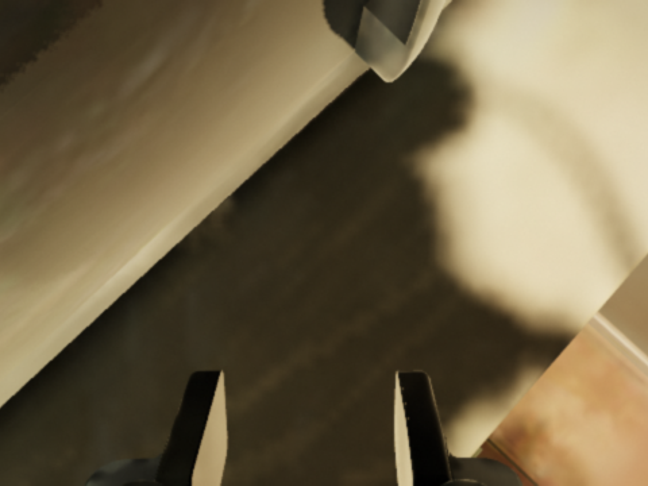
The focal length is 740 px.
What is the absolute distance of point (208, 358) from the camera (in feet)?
1.12

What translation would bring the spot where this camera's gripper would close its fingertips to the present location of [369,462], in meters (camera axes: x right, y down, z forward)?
(0.023, 0.062, 0.168)

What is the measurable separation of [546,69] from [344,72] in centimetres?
11.0

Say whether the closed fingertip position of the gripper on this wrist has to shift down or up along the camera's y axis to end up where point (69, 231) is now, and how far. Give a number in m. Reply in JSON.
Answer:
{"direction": "up", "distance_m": 0.040}

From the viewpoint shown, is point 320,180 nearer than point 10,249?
No

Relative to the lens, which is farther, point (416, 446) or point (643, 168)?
point (643, 168)

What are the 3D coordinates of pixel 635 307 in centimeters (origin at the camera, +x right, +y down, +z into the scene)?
(45.4, 9.4, 107.2)

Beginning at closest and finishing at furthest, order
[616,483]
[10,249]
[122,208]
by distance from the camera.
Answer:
[10,249] < [122,208] < [616,483]

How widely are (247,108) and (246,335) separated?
12.9cm

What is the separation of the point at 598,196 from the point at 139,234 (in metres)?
0.22

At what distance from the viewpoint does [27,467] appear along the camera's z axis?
13.21 inches

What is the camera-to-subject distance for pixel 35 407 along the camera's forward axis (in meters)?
0.34

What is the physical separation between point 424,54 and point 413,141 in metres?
0.04

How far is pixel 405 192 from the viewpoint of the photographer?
353 millimetres

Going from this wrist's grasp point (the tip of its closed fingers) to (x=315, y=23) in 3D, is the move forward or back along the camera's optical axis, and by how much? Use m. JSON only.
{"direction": "forward", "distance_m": 0.071}

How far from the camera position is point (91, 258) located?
246 mm

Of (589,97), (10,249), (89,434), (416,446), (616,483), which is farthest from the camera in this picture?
(616,483)

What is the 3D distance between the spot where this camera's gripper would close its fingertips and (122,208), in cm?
10.1

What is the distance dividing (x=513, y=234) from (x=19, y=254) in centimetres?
22.7

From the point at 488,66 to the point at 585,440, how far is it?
40.33 inches

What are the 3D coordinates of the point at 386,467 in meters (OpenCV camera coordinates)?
(0.028, 0.101, 0.333)

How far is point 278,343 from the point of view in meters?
0.34

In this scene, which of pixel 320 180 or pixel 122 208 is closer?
pixel 122 208

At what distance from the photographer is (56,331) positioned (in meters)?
0.29

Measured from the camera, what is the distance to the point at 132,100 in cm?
18.3

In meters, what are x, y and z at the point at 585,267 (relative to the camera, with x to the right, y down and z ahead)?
(0.123, 0.012, 0.346)

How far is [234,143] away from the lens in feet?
0.89
